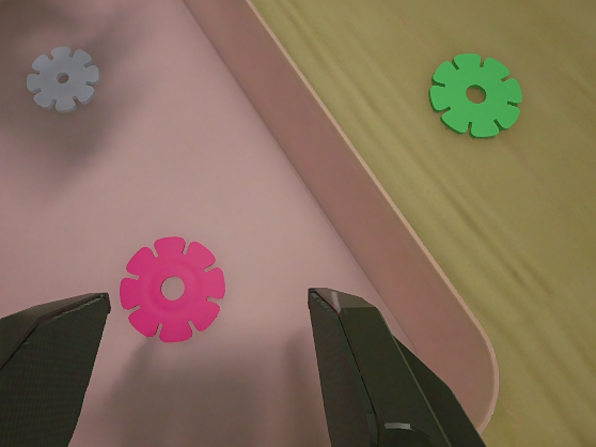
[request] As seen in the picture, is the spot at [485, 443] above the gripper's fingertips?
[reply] No.
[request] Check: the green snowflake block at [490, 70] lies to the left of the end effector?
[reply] no
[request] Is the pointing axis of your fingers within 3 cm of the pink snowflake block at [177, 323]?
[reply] no
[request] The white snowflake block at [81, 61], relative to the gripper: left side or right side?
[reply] left
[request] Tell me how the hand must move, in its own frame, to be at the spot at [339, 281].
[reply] The fingertips will meet the spot at [339, 281] after a gripper-frame move of 4.6 cm right, 2.4 cm down and 5.4 cm forward.
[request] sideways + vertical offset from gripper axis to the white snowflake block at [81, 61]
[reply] It's 6.7 cm left and 6.0 cm up in the gripper's frame.
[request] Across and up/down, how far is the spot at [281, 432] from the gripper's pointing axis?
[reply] To center the spot at [281, 432] on the tool axis, the gripper moves 2.2 cm right and 7.1 cm down.
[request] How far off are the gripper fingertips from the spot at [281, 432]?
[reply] About 7.7 cm straight-line.
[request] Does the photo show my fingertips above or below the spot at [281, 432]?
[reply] The fingertips appear above the spot at [281, 432] in the photo.
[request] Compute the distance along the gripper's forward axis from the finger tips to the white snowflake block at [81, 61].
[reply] That'd be 10.6 cm.
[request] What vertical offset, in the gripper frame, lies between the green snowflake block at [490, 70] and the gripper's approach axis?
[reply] Moving 5.6 cm up aligns it.
